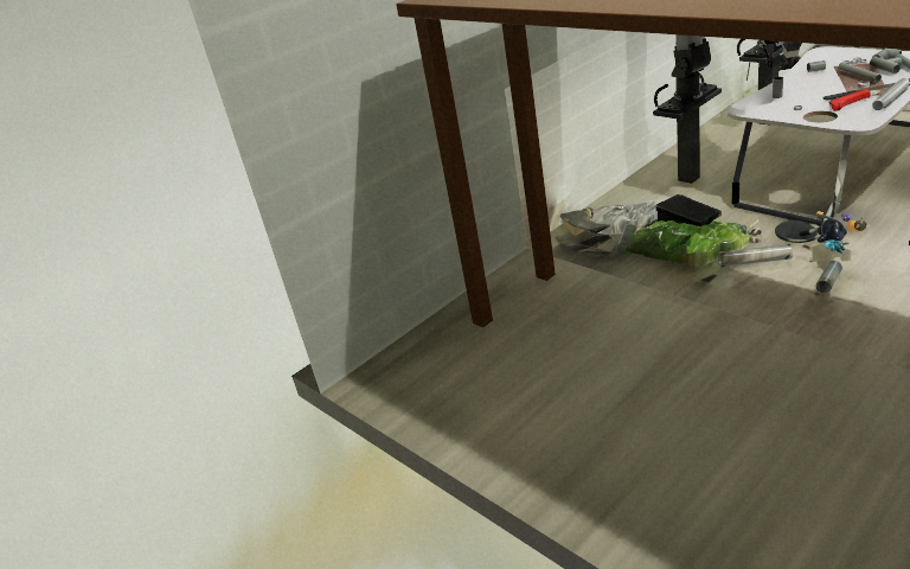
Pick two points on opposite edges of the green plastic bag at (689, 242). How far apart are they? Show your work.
Physical span ≈ 27.8 cm
Edge pixels: (630, 244), (748, 242)
Span in the image = √((748 - 630)² + (244 - 242)²) = 118 px
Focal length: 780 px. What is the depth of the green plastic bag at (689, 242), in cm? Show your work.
Depth = focal length × physical span / span in the image = 780 × 27.8 / 118 = 183.8 cm
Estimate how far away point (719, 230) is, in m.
1.91
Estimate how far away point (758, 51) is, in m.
2.33
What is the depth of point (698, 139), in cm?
218.4
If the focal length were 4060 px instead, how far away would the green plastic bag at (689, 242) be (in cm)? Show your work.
Depth = focal length × physical span / span in the image = 4060 × 27.8 / 118 = 956.5 cm
